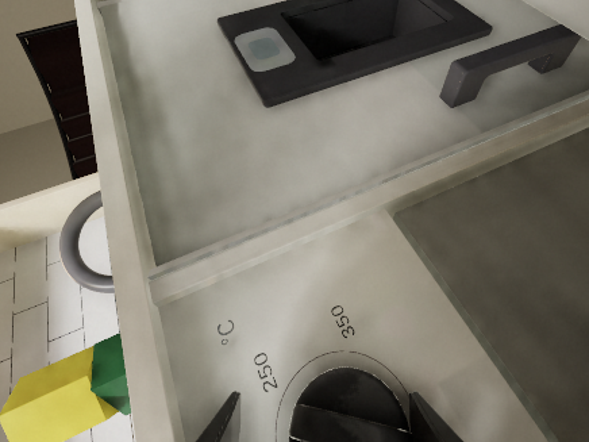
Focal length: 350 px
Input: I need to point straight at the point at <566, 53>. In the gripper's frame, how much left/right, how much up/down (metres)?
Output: 0.161 m right, 0.166 m up
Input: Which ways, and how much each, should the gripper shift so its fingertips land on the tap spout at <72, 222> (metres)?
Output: 0.280 m left, 0.049 m up, 0.286 m forward
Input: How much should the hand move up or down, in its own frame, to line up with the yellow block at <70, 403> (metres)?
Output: 0.029 m down
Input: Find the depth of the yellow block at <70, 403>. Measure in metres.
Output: 0.172 m
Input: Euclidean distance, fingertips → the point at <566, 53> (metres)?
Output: 0.251 m
